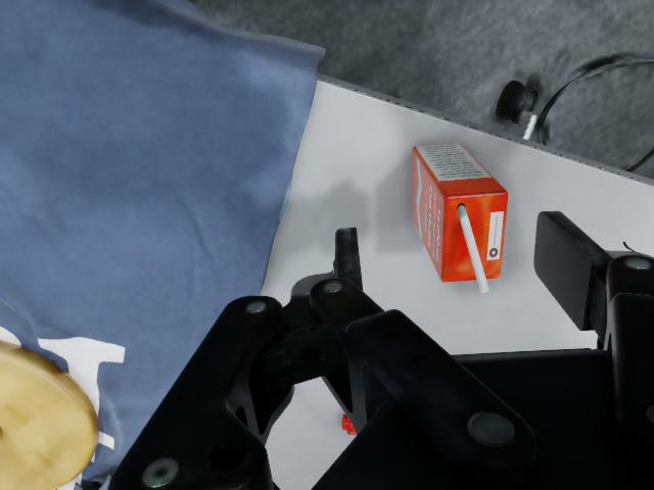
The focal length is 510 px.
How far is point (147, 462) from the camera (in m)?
0.08
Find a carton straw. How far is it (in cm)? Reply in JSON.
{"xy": [468, 235], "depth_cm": 24.5}
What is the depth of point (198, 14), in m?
0.33
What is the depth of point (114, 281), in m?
0.36
